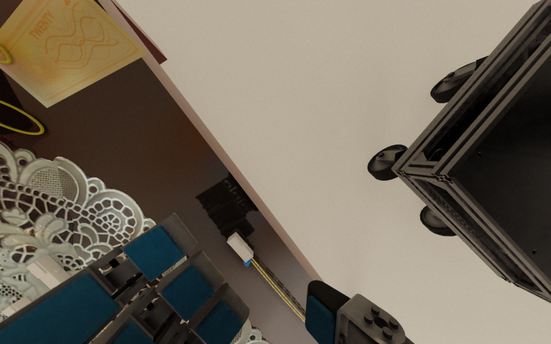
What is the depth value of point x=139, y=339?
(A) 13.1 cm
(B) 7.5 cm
B
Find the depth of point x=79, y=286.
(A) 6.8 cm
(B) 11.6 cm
A
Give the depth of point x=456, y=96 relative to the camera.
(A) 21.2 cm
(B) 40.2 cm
B
